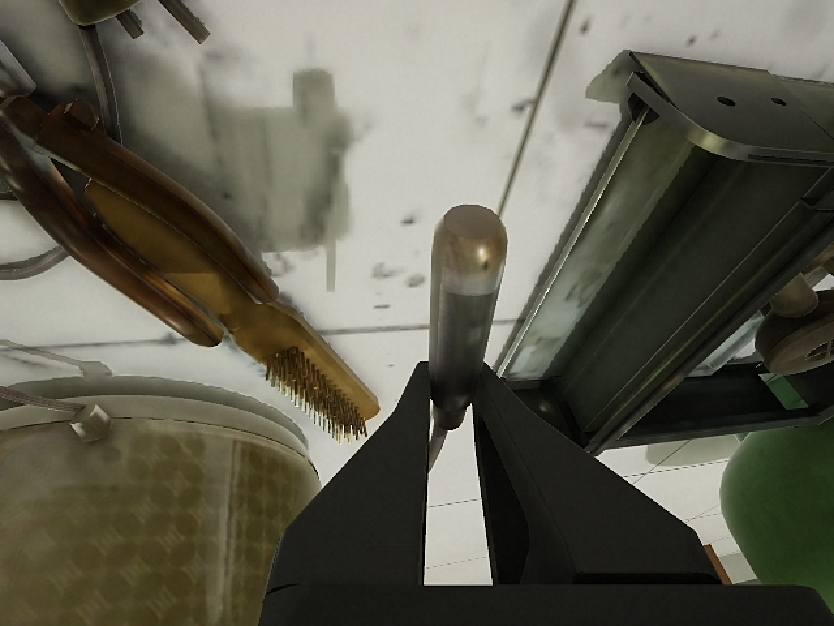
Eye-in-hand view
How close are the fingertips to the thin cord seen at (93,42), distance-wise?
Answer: 15.8 centimeters.
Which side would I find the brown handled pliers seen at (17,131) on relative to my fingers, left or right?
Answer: Left.
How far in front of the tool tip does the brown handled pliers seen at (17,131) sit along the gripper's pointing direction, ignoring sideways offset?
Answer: 6.8 centimeters.
